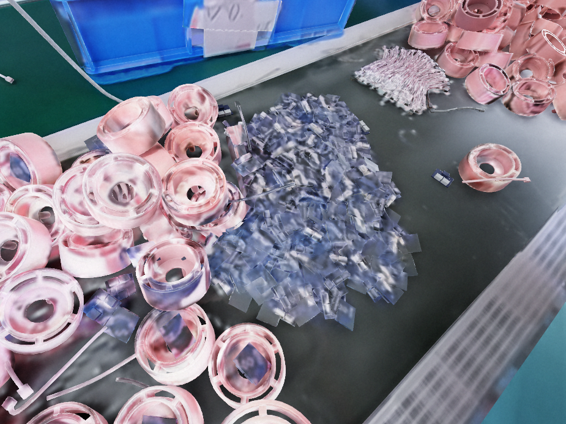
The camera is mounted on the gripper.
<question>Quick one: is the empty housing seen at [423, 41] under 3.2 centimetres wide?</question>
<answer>Nope</answer>
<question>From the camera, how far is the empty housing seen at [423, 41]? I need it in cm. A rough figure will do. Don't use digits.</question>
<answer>Fifty centimetres</answer>
